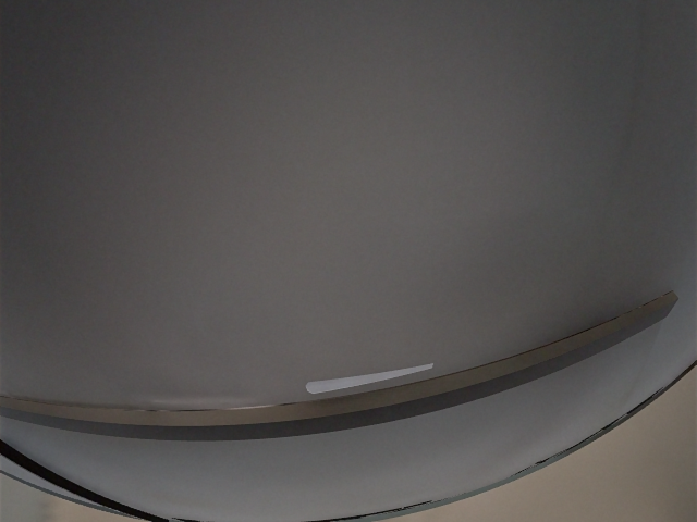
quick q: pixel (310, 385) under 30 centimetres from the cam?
yes

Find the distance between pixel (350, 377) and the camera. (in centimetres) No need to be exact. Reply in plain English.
The scene depth at pixel (350, 377) is 15 centimetres.

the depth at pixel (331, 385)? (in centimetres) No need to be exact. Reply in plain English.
Relative to the camera, pixel (331, 385) sits at a depth of 15 centimetres.

